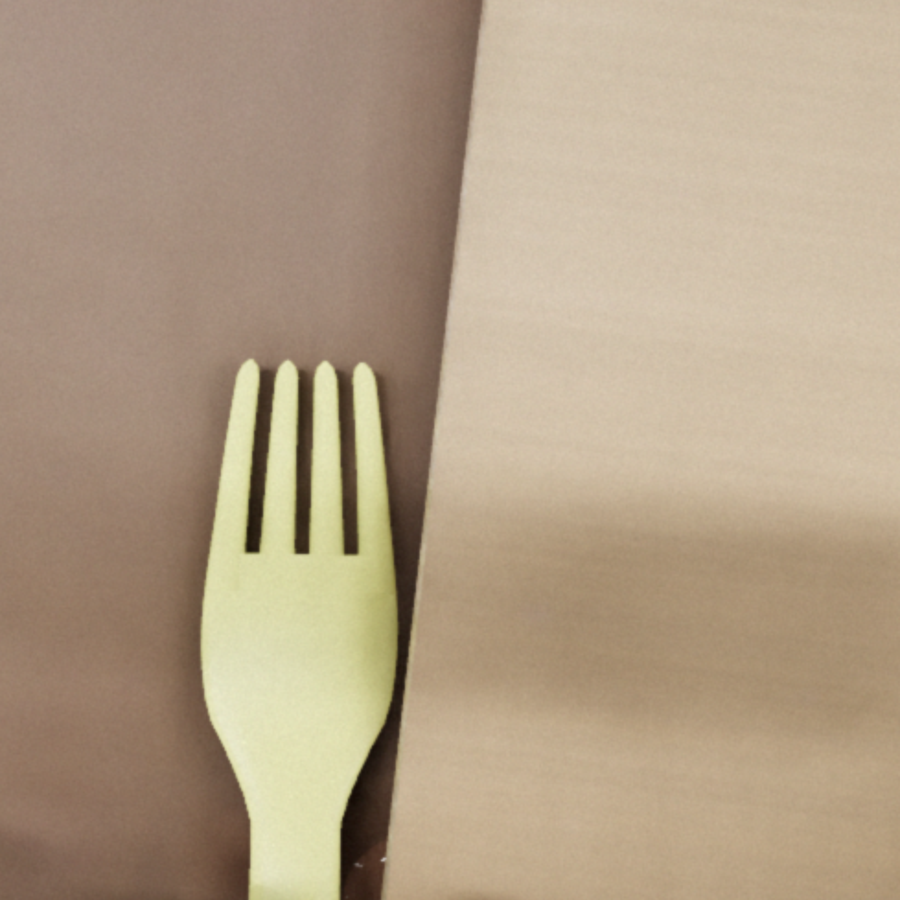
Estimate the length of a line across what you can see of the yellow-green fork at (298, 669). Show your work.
Actual size: about 2.7 cm
Edges: (202, 669), (395, 669)
Size in the image = 395 - 202 = 193 px
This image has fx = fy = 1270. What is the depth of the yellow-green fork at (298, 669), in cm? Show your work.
Distance from the camera = focal length * actual size / size in the image = 1270 * 2.7 / 193 = 17.8 cm
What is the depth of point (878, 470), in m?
0.167
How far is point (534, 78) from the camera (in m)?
0.164
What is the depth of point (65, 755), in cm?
18.7
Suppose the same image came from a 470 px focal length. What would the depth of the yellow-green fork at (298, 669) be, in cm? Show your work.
Distance from the camera = focal length * actual size / size in the image = 470 * 2.7 / 193 = 6.6 cm
